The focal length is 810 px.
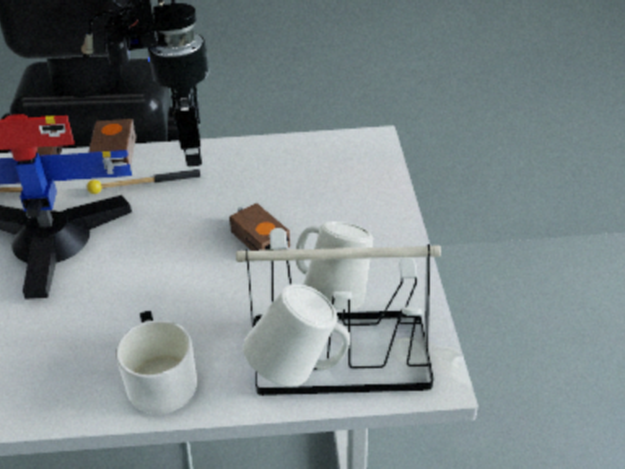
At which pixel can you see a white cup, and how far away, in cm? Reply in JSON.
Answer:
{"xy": [170, 359], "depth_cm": 101.7}

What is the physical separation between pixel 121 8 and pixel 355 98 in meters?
1.939

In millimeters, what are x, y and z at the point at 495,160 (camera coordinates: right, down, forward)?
(581, -235, 2599)

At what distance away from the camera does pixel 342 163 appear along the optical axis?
133.8 cm

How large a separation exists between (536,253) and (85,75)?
1.388 m

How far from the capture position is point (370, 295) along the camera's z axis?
1.108 meters

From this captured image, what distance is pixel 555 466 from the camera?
175.9 cm

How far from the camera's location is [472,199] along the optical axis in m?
2.453

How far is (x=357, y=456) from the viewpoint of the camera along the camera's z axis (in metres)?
1.489

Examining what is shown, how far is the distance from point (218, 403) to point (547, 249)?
1.518m

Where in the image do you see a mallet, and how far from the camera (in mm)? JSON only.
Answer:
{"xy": [173, 176], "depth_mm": 1302}

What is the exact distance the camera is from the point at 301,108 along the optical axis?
9.384 ft

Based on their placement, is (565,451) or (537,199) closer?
(565,451)

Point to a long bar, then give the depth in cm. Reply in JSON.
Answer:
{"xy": [88, 166], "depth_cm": 115.4}

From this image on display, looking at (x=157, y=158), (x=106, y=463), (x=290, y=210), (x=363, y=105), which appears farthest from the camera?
(x=363, y=105)

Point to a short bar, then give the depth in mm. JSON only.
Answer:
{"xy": [20, 139], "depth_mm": 1065}

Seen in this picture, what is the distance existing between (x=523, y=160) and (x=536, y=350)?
0.797m

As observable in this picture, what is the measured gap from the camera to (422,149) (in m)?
2.656

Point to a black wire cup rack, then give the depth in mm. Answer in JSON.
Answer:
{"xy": [277, 243], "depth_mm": 966}

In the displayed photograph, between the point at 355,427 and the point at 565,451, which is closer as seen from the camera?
the point at 355,427

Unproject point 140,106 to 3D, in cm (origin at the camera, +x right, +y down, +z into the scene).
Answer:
(-29.6, -22.1, 139.2)

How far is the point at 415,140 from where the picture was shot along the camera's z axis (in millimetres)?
2692

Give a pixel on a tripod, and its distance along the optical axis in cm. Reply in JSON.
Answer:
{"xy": [51, 245], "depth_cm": 115.2}
